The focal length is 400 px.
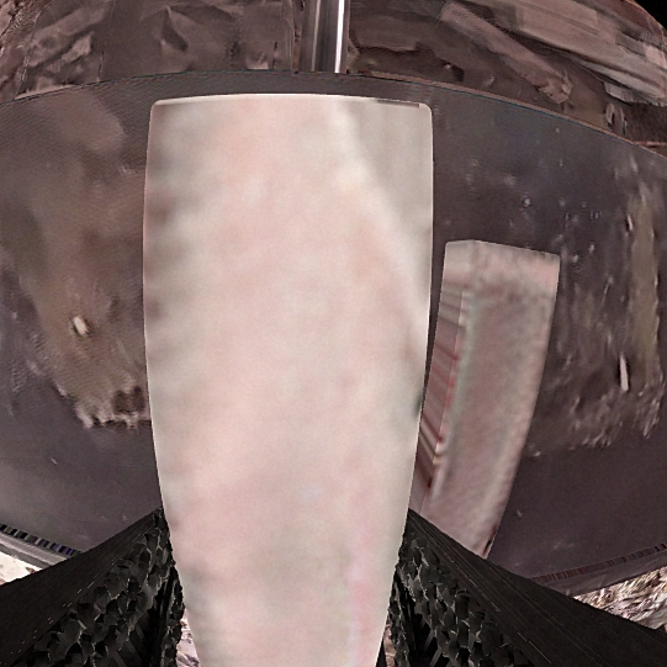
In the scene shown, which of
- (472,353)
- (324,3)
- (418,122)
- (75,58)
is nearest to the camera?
(418,122)

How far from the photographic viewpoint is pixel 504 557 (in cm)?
21.3

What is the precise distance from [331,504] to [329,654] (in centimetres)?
5.2

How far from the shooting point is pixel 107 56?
0.255m

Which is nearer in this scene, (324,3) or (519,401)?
(519,401)

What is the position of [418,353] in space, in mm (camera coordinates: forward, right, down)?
(68, 15, 3)

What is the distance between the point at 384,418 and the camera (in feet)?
0.228

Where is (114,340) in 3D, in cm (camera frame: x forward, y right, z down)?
(17.5, -10.7, 0.4)

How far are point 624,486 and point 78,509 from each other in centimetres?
35.6

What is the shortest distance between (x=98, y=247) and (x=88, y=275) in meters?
0.015

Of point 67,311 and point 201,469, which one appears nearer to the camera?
point 201,469

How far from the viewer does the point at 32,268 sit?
16.5 cm

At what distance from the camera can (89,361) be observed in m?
0.177

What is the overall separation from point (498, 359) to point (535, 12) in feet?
1.856

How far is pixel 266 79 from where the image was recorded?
0.510 ft

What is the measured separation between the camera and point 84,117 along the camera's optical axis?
6.00 inches

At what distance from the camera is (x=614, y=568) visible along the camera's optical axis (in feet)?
0.719
